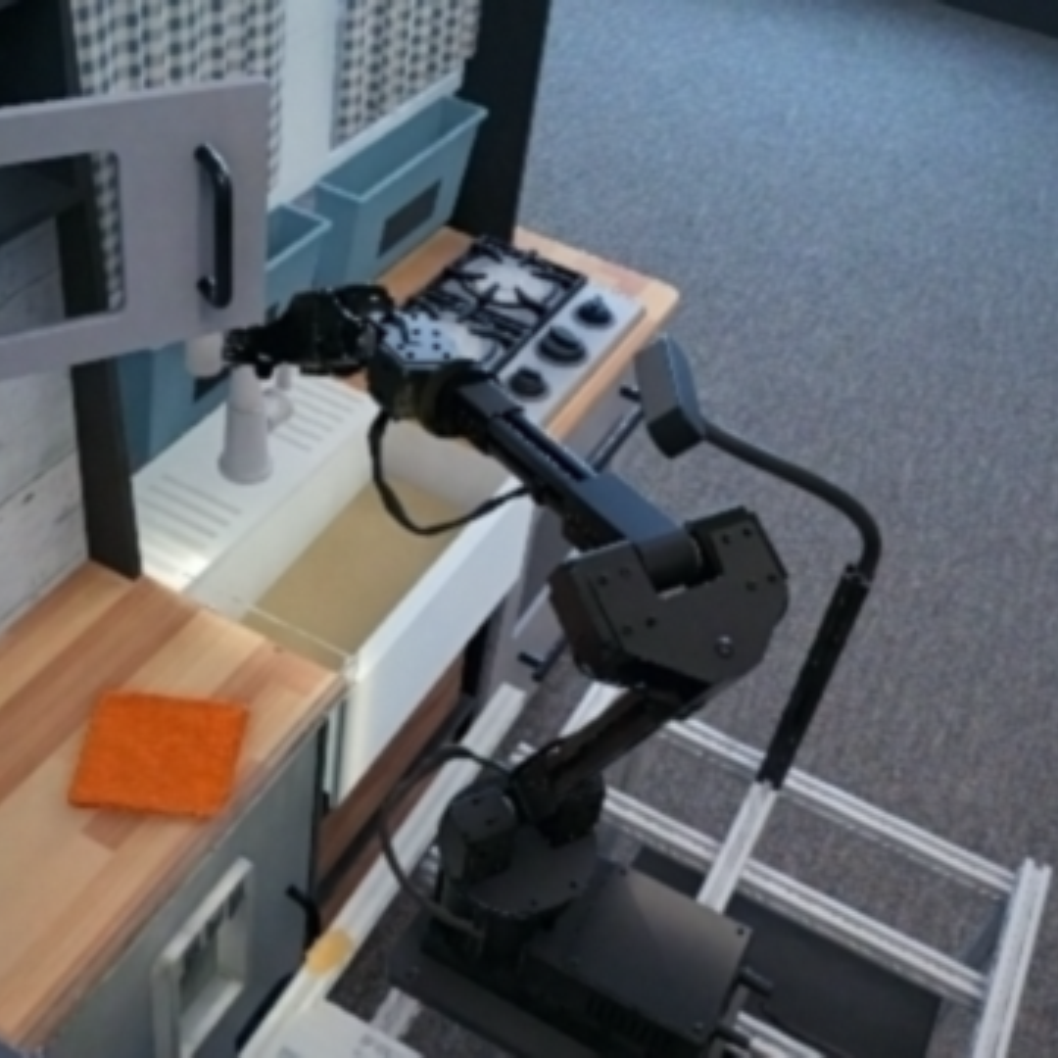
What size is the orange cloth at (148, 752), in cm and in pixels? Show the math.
Real size ~ 11.1 cm
Edge pixels: (82, 746), (237, 762)
Size in pixels = sqrt((237 - 82)**2 + (762 - 746)**2) = 156 px
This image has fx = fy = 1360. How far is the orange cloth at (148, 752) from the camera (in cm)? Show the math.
Depth = focal length * real size / size in pixels = 1360 * 11.1 / 156 = 96.8 cm
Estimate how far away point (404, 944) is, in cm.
88.2
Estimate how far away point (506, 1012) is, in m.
0.86
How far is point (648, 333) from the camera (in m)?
1.48
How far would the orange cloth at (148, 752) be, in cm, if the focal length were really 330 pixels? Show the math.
Depth = focal length * real size / size in pixels = 330 * 11.1 / 156 = 23.5 cm
